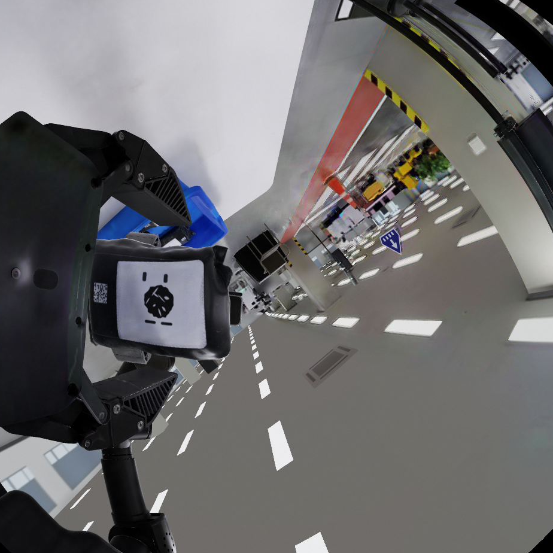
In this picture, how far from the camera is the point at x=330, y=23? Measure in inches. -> 42.0
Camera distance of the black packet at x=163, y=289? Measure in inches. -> 6.5
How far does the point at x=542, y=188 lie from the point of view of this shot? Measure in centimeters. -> 74.1
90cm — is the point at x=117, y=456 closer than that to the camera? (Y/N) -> Y
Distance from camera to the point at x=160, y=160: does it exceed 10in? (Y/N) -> N
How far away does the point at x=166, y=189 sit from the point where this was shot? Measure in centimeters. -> 13.5
